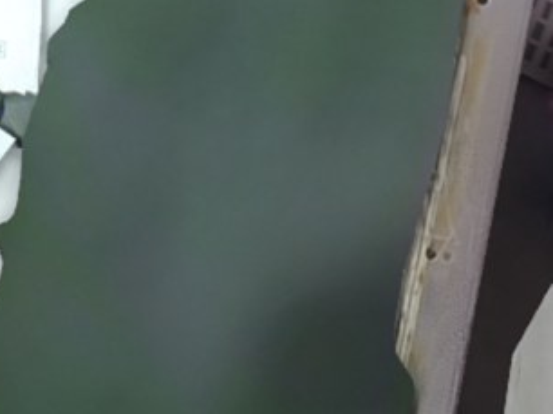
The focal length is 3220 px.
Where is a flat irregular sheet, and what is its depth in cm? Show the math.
Pixel: (246, 31)
Endpoints: (27, 127), (429, 179)
Apparent size = sqrt((429 - 27)^2 + (179 - 127)^2) = 405 px
True size: about 27.6 cm
Distance = focal length * true size / apparent size = 3220 * 27.6 / 405 = 219.4 cm
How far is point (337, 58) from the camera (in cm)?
221.8
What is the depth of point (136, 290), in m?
2.150
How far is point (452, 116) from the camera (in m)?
2.214
